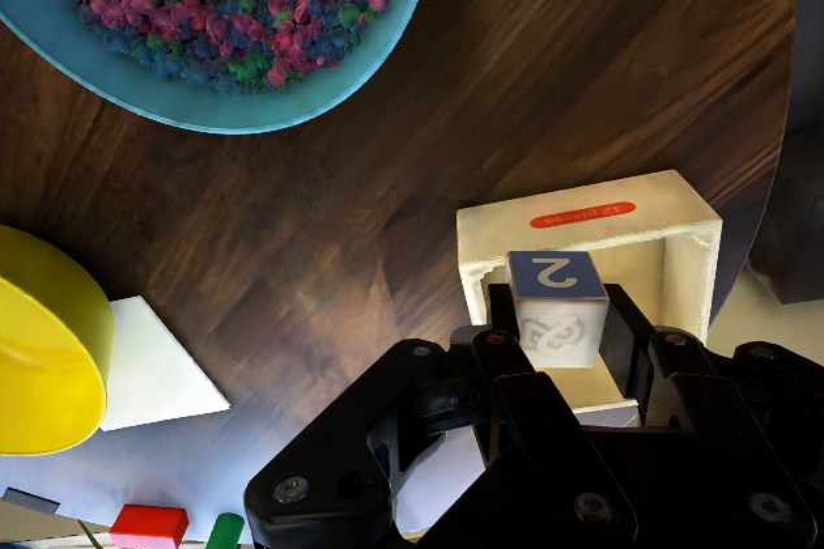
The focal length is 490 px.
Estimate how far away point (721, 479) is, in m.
0.077
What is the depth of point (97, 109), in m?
0.266
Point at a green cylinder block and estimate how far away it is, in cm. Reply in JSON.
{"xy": [219, 536], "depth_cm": 48.7}
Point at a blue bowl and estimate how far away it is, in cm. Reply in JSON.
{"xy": [118, 84], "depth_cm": 20.1}
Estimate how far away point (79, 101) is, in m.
0.263
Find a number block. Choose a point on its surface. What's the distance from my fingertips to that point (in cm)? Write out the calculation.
Where the fingertips would meet: pixel (550, 309), depth ≈ 17.1 cm
Number block: pixel (551, 309), depth ≈ 15.3 cm
Forward = object depth − fingertip depth = 15.3 − 17.1 = -1.8 cm
Right of the fingertips ≈ -0.3 cm
Down from the fingertips ≈ -0.1 cm
Total distance = √(forward² + right² + down²) = √((-1.8)² + (-0.3)² + (-0.1)²) = 1.8 cm
